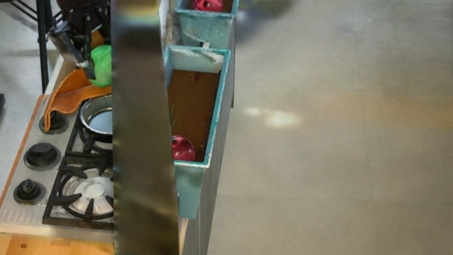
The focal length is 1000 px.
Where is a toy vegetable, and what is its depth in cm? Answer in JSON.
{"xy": [203, 0], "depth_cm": 164.8}
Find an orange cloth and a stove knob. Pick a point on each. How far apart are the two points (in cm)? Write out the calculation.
Orange cloth: pixel (76, 80), depth ≈ 169.8 cm
Stove knob: pixel (43, 156), depth ≈ 157.8 cm
Difference in the image plane ≈ 13.0 cm
Depth difference = 169.8 - 157.8 = 12.0 cm
Distance = √(difference in the image plane² + depth difference²) = √(13.0² + 12.0²) = 17.7 cm
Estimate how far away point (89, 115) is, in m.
1.631
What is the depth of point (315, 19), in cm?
285.7
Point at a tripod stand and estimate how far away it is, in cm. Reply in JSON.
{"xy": [43, 23], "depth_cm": 253.8}
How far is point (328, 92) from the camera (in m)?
2.613
